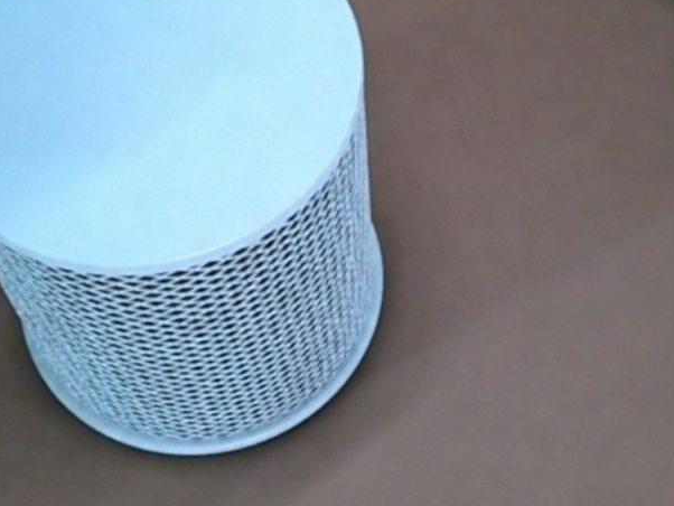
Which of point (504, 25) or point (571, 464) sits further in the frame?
point (504, 25)

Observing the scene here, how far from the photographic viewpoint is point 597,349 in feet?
1.053

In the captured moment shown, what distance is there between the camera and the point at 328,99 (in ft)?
0.789

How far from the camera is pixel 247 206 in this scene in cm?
23.1

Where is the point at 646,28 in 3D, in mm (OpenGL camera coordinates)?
(89, 64, -364)

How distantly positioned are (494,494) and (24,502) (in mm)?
111

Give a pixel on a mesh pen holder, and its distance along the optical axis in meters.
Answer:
[202, 99], 0.241 meters

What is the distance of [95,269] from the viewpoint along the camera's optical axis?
0.228 metres

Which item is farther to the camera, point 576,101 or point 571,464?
point 576,101

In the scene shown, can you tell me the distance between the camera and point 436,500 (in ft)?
1.003

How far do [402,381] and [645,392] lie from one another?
60 mm

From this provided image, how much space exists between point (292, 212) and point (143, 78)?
0.040 m

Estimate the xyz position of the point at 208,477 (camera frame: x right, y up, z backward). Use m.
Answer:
(-0.030, -0.053, -0.310)

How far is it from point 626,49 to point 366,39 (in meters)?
0.074

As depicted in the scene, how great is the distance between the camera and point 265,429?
0.309 meters

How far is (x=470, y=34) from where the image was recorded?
1.197 feet

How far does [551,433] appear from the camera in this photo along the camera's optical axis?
31.2cm

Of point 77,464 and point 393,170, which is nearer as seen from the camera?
point 77,464
